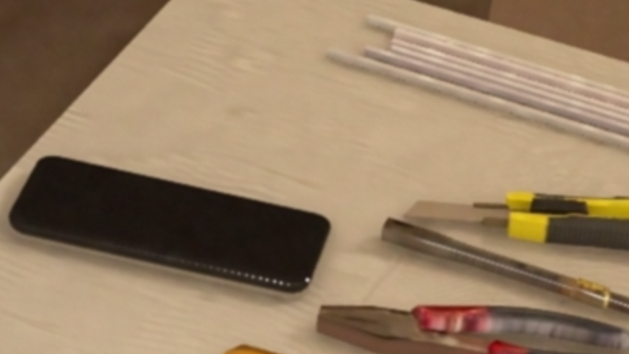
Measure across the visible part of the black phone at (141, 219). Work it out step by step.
Physical size: about 17.0 cm
Edges: (20, 192), (320, 259)
Apparent size = sqrt((320 - 20)^2 + (259 - 192)^2) = 307 px
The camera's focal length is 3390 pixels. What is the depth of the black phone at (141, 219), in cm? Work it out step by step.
Depth = focal length * physical size / apparent size = 3390 * 17.0 / 307 = 187.7 cm
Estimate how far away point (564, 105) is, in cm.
202.1
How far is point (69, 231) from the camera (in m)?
1.838
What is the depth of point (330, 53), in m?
2.045
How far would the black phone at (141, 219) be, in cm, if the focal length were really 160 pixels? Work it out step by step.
Depth = focal length * physical size / apparent size = 160 * 17.0 / 307 = 8.9 cm
